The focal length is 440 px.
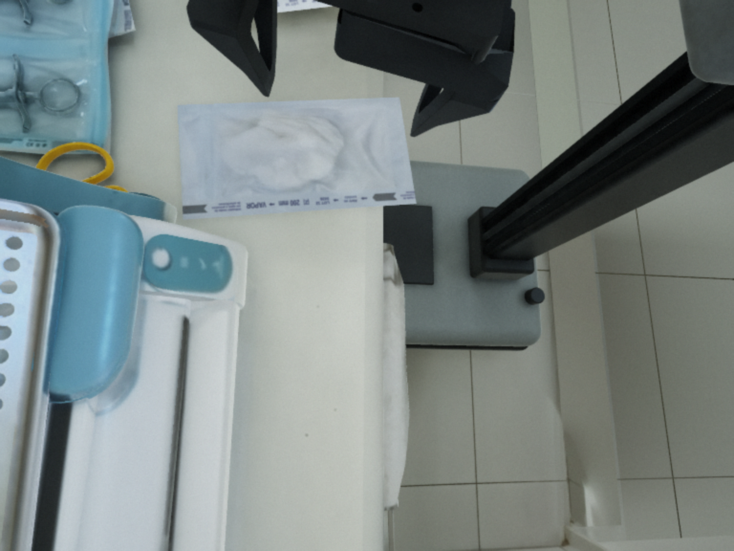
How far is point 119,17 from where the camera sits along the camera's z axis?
34.5cm

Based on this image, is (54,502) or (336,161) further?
(336,161)

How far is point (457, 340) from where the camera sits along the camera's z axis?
3.481 ft

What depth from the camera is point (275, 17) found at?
0.225 m

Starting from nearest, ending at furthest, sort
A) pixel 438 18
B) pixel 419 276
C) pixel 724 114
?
pixel 438 18 < pixel 724 114 < pixel 419 276

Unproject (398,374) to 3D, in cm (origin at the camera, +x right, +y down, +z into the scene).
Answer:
(2.7, 8.6, 38.4)

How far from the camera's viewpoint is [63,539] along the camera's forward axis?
18.4cm

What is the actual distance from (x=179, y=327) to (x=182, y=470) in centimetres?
7.5

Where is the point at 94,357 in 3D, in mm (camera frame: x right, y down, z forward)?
(-118, 35, 192)

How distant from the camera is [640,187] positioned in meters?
0.618

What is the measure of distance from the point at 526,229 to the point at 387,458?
1.941 feet

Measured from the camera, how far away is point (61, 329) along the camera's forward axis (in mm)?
193

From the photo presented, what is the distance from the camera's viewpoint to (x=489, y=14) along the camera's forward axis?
159mm

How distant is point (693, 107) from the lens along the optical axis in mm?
493

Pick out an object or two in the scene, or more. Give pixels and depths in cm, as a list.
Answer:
- white gauze pouch (269,164): 34.0 cm
- yellow scissors (109,165): 31.8 cm

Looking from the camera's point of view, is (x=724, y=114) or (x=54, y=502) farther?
(x=724, y=114)

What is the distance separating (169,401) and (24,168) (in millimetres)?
146

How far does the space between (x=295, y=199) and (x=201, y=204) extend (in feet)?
0.231
